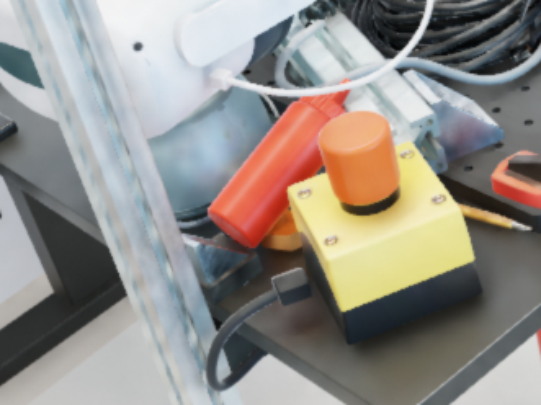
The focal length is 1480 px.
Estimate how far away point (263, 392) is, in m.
1.79
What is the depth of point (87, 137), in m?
0.72
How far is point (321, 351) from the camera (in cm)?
76.0
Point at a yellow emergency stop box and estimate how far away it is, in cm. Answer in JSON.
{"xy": [373, 262], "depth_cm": 73.2}
